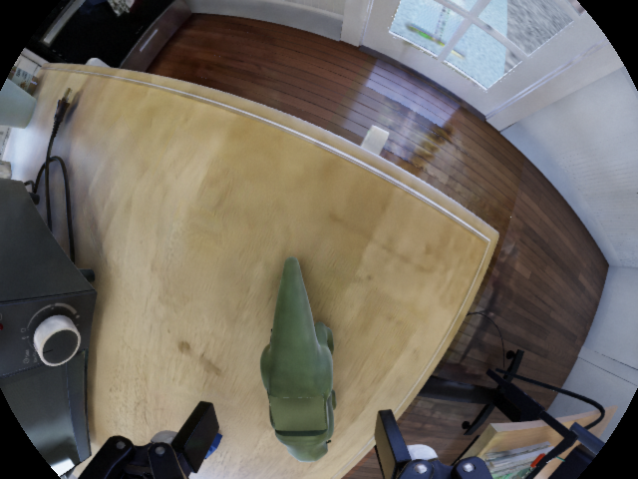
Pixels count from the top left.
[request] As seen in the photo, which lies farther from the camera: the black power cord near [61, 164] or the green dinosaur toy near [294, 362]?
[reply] black power cord
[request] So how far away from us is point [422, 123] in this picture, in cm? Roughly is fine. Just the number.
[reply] 107
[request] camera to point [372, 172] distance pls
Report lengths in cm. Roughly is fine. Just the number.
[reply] 16
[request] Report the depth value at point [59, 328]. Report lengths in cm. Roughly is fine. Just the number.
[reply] 9
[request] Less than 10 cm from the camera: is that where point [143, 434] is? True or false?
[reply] false
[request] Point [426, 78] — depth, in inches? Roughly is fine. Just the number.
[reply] 41
